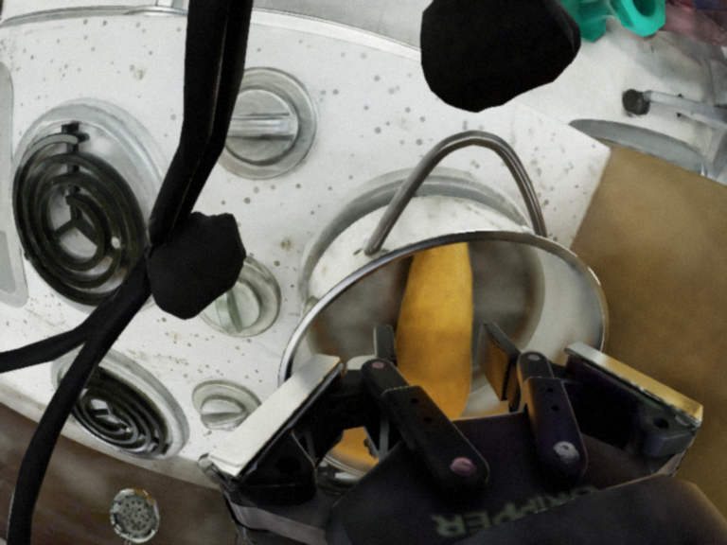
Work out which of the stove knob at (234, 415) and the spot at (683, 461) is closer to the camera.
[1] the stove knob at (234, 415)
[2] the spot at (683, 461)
[2] the spot at (683, 461)
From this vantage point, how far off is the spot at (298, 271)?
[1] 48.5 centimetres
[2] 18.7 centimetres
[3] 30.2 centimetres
[2] 18.7 centimetres
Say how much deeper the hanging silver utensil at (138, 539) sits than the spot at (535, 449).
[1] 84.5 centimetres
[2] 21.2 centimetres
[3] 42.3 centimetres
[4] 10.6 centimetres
[4] 10.6 centimetres
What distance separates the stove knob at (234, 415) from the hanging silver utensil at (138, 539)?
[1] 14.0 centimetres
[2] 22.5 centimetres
[1] 14.0 centimetres
